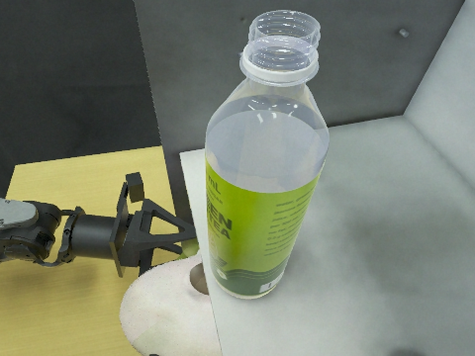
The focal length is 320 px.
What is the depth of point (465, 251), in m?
0.273
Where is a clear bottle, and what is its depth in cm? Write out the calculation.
Position in the image: (252, 182)
Edges: (206, 131), (320, 174)
Size in pixels = √((320 - 206)² + (174 - 131)²) = 122 px
True size ≈ 5.7 cm
Distance from the camera = focal length · true size / size in pixels = 320 · 5.7 / 122 = 15.0 cm
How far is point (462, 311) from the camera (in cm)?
24.2
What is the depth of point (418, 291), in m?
0.253
